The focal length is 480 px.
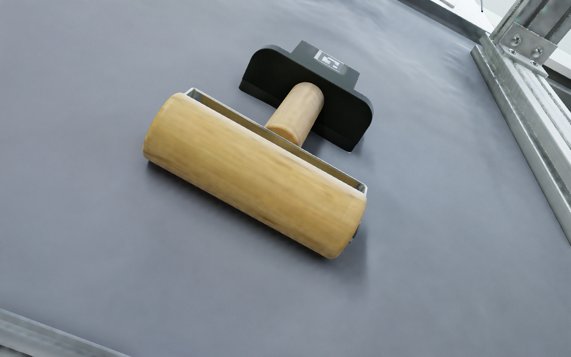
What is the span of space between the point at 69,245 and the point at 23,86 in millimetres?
116

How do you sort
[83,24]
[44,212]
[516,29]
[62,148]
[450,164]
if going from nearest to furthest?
[44,212] → [62,148] → [83,24] → [450,164] → [516,29]

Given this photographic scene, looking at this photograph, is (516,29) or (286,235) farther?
(516,29)

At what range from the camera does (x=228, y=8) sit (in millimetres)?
478

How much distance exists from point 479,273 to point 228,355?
205 millimetres

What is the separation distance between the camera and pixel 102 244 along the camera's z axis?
21.6 centimetres

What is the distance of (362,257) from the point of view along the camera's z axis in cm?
28.7

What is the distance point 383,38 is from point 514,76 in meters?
0.177

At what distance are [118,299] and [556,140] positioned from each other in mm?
470

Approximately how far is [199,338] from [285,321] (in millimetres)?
44

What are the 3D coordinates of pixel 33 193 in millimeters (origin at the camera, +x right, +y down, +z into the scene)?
(-116, 7, 222)

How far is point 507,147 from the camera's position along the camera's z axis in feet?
1.763

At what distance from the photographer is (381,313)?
26.0cm

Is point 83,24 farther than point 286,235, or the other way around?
point 83,24

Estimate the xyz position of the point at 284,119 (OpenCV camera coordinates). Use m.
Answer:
(-0.001, -0.037, 0.300)

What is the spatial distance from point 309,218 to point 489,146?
0.340m

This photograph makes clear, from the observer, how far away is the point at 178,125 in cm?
24.5

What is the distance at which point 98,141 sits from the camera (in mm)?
265

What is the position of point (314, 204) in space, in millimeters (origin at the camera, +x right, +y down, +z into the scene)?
(15, 13, 247)

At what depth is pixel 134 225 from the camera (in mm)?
231

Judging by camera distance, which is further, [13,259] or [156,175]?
[156,175]

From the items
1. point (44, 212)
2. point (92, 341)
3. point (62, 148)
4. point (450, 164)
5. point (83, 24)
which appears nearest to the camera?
point (92, 341)

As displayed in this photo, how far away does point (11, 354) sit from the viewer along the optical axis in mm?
171
